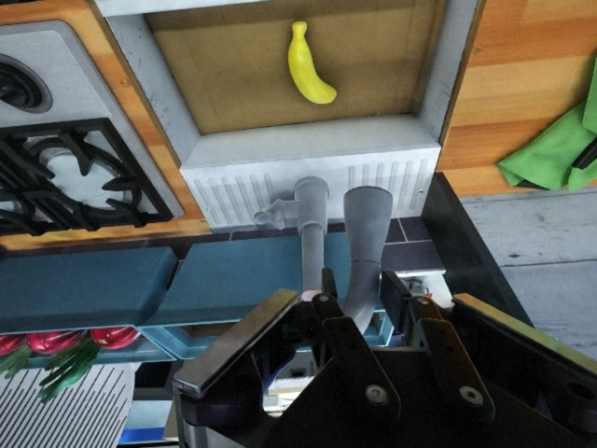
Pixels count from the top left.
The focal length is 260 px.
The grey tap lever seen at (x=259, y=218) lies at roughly 26cm from the camera.
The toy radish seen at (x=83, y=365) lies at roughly 30cm from the camera.
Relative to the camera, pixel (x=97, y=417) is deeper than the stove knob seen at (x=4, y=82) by 71cm.
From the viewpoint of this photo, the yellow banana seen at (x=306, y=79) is 30cm away.
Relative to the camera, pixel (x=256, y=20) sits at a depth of 28cm.
